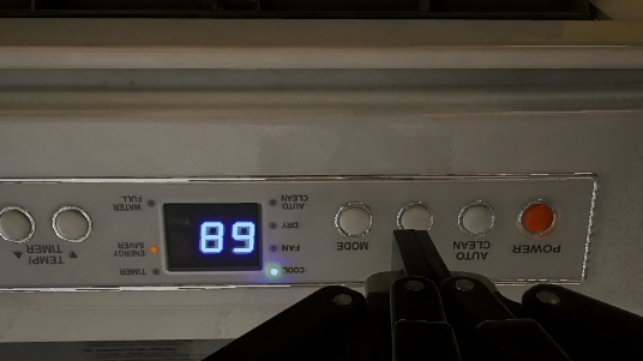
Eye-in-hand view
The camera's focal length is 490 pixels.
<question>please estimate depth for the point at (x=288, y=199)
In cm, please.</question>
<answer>19.9 cm</answer>
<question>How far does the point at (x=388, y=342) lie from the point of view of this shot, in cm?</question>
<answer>11.6 cm</answer>
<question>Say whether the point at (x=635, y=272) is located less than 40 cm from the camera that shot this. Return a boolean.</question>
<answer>true</answer>
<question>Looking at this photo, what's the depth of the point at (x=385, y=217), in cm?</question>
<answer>20.2 cm</answer>
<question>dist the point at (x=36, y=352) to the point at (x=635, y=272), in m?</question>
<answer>0.286 m</answer>
